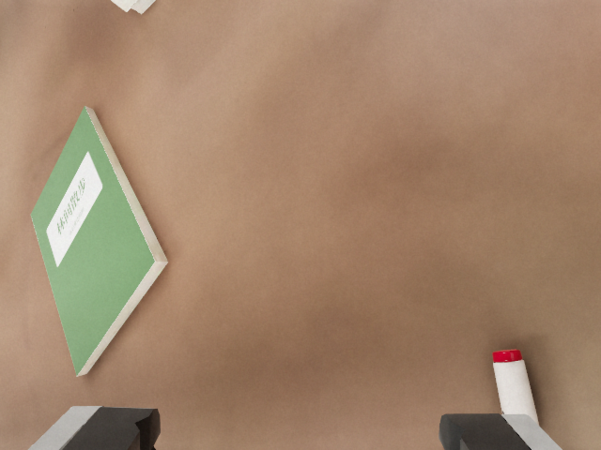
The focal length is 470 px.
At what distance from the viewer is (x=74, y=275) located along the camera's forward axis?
0.500 metres

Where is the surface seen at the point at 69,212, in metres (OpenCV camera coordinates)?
(-0.256, -0.014, 0.524)

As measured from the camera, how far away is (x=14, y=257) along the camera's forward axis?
2.080 ft

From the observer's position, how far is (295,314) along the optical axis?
0.326 meters

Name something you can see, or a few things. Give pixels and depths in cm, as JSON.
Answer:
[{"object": "pen", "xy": [513, 392], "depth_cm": 22.1}, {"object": "book", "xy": [98, 291], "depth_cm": 46.4}]

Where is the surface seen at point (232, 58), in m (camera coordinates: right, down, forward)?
(-0.058, -0.141, 0.398)

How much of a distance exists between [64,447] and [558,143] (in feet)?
0.798

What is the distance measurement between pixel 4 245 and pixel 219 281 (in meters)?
0.451

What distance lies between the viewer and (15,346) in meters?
0.600

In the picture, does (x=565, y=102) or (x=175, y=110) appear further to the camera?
(x=175, y=110)

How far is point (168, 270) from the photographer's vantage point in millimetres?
420

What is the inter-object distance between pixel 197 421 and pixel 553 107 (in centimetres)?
33.0

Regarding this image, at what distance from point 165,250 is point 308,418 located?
201 millimetres

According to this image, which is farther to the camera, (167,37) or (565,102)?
(167,37)

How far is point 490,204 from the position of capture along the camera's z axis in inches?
9.91

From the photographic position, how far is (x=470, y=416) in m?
0.081

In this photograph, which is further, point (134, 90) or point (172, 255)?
point (134, 90)

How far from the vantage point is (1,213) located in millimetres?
681
